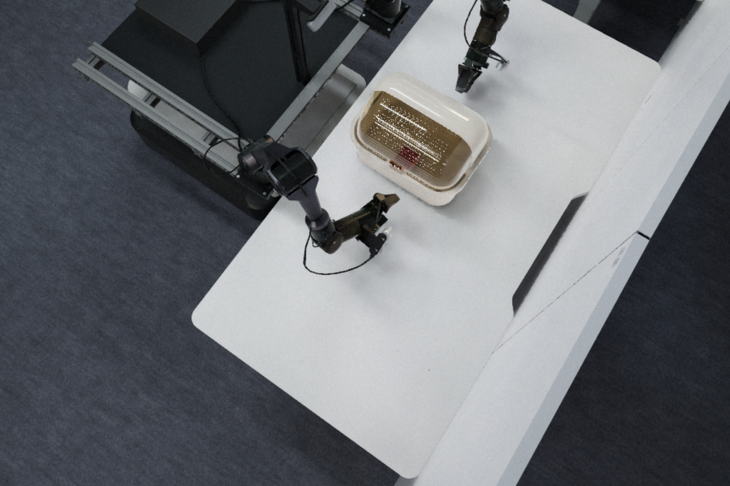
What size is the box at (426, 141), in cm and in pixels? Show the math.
Actual size ≈ 33.4 cm
Edges: (365, 103), (473, 171)
Size in pixels = √((473 - 365)² + (171 - 103)²) = 128 px
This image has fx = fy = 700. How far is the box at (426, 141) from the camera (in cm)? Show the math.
Depth = focal length · actual size / size in pixels = 700 · 33.4 / 128 = 182.7 cm
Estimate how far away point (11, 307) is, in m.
2.598
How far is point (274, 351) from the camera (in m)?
1.802
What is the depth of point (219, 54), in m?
2.086
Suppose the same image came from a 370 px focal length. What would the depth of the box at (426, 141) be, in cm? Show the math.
Depth = focal length · actual size / size in pixels = 370 · 33.4 / 128 = 96.5 cm
